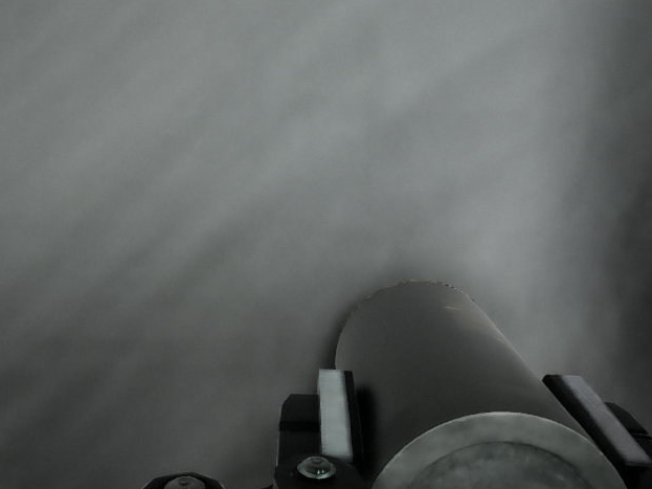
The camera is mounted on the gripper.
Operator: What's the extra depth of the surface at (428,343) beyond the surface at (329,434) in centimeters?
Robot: 2.1
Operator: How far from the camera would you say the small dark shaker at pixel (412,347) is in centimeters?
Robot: 15.7
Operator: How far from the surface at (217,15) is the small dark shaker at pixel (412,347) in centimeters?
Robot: 10.2
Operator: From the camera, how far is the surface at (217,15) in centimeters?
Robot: 20.9
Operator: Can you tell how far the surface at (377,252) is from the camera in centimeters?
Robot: 21.8
